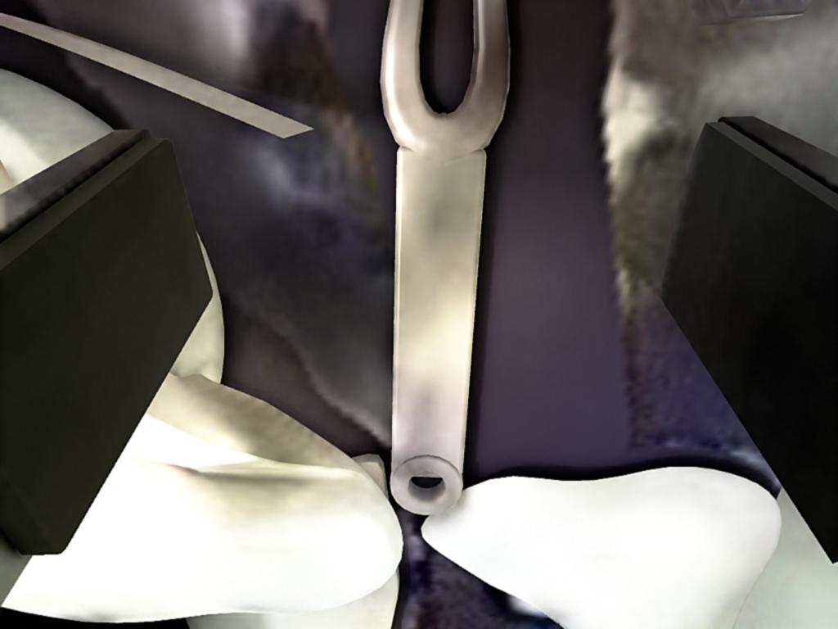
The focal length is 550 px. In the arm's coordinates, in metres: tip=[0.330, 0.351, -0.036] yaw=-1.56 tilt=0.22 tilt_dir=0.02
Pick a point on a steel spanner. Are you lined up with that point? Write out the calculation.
Steel spanner: pixel (428, 242)
Where the gripper would land: (430, 168)
Gap right in the image ≈ 0.000 m
Gap up in the image ≈ -0.016 m
Image right, in the arm's axes = (cos(yaw), sin(yaw)) = (cos(-1.56), sin(-1.56)) = (0.011, -1.000)
Image up, in the arm's axes = (-sin(yaw), cos(yaw)) = (1.000, 0.011)
Move = gap right · image right + gap up · image up = 0.000 · (0.011, -1.000) + (-0.016) · (1.000, 0.011) = (-0.016, 0.000) m
Goal = tip + move = (0.330, 0.351) + (-0.016, 0.000) = (0.314, 0.351) m
Distance to move = √((-0.016)² + 0.000²) = 0.016 m
Lined up (within 0.02 m)? 0.016 < 0.02, so yes
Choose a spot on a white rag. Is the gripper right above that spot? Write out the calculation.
White rag: pixel (635, 561)
Where the gripper would land: (430, 168)
Gap right in the image ≈ 0.056 m
Gap up in the image ≈ -0.106 m
Image right, in the arm's axes = (cos(yaw), sin(yaw)) = (cos(-1.56), sin(-1.56)) = (0.011, -1.000)
Image up, in the arm's axes = (-sin(yaw), cos(yaw)) = (1.000, 0.011)
Move = gap right · image right + gap up · image up = 0.056 · (0.011, -1.000) + (-0.106) · (1.000, 0.011) = (-0.105, -0.057) m
Goal = tip + move = (0.330, 0.351) + (-0.105, -0.057) = (0.225, 0.294) m
Distance to move = √((-0.105)² + (-0.057)²) = 0.119 m
Lined up (within 0.02 m)? 0.119 ≥ 0.02, so no
